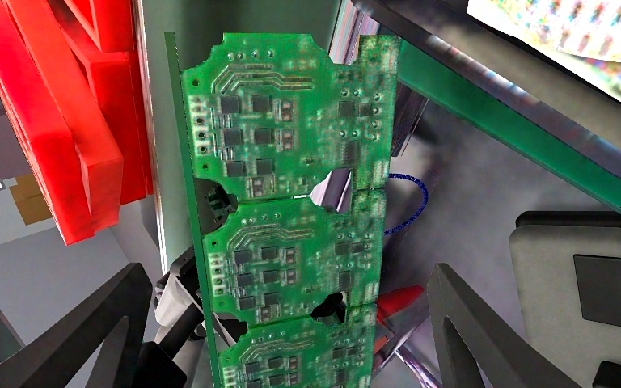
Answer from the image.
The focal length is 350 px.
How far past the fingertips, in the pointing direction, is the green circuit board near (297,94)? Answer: ~5 centimeters
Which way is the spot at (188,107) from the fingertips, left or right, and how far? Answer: 3 centimeters left
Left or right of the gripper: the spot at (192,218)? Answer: left
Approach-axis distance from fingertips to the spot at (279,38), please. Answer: ~6 centimeters
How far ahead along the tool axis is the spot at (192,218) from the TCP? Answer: ~3 centimeters
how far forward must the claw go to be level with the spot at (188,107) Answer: ~4 centimeters
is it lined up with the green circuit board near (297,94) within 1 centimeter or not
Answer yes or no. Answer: no
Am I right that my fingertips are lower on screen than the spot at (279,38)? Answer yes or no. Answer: yes
